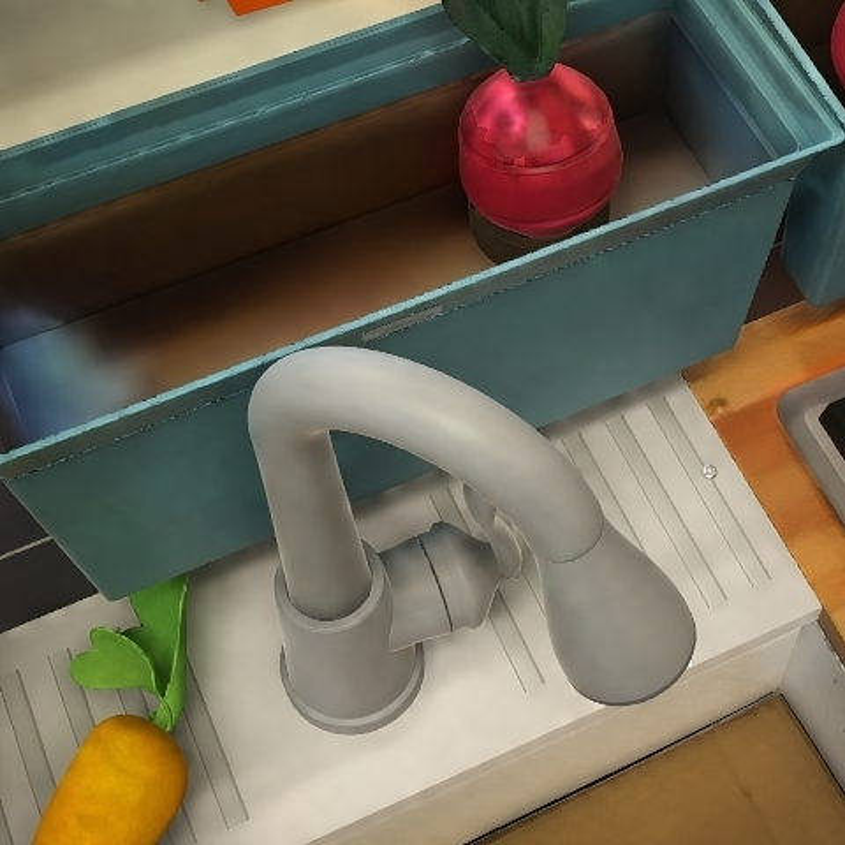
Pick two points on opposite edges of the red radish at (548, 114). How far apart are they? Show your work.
Actual size ≈ 4.6 cm
Edges: (459, 123), (610, 108)
Size in the image = sqrt((610 - 459)^2 + (123 - 108)^2) = 152 px
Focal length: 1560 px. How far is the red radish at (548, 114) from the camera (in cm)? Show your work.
Distance from the camera = focal length * actual size / size in the image = 1560 * 4.6 / 152 = 47.2 cm
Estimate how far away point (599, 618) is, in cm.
38.6
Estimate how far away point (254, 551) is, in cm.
57.1
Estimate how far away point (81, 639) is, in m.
0.55
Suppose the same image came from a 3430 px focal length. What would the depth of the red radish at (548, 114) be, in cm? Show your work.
Distance from the camera = focal length * actual size / size in the image = 3430 * 4.6 / 152 = 103.8 cm
